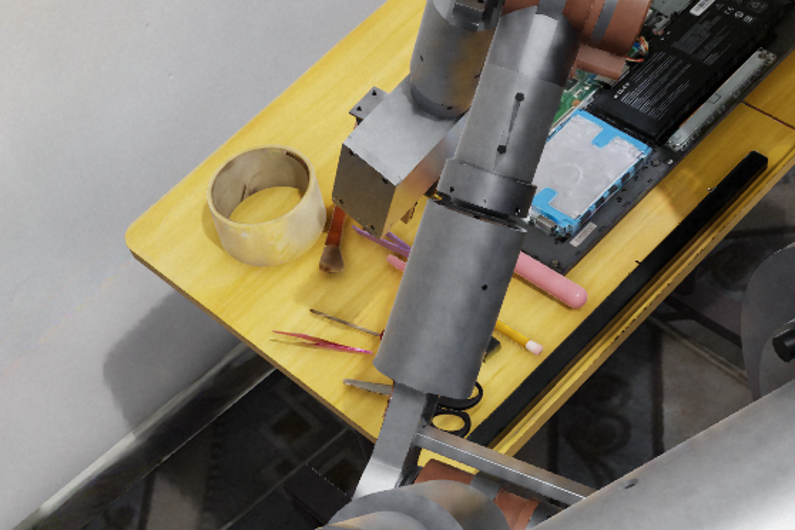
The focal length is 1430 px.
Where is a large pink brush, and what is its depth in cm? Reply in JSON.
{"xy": [563, 288], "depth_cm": 108.3}
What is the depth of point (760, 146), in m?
1.14
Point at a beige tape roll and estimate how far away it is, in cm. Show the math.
Location: (271, 161)
Opposite edges: (248, 148), (286, 261)
Size in pixels = √((286 - 248)² + (261 - 148)²) = 119 px
Actual size ≈ 10.0 cm
Distance = focal length × actual size / size in pixels = 1430 × 10.0 / 119 = 120.2 cm
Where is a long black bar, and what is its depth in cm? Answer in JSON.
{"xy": [695, 224], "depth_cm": 109.5}
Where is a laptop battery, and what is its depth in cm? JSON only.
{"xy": [660, 80], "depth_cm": 116.4}
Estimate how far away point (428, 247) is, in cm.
77.5
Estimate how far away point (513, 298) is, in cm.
110.8
